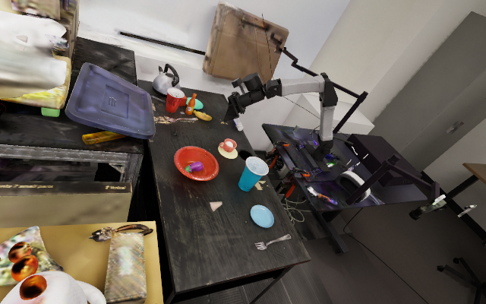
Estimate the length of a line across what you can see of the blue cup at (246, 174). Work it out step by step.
Real size ~ 13.7 cm
Opposite edges: (238, 183), (262, 160)
Size in pixels = sqrt((262 - 238)**2 + (183 - 160)**2) = 33 px
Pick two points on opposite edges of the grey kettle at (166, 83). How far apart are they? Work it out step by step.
Real size ~ 15.0 cm
Opposite edges: (161, 96), (173, 67)
Size in pixels = sqrt((173 - 161)**2 + (96 - 67)**2) = 31 px
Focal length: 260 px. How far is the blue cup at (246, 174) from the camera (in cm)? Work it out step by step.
Distance = focal length * real size / size in pixels = 260 * 13.7 / 33 = 107.9 cm
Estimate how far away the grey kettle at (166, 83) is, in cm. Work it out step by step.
Distance = focal length * real size / size in pixels = 260 * 15.0 / 31 = 125.8 cm
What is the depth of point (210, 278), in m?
0.75
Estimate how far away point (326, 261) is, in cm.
196.8
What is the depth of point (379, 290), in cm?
196.8
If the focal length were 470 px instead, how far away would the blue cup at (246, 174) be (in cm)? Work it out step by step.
Distance = focal length * real size / size in pixels = 470 * 13.7 / 33 = 195.1 cm
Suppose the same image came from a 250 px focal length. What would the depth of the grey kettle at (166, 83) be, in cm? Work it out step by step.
Distance = focal length * real size / size in pixels = 250 * 15.0 / 31 = 121.0 cm
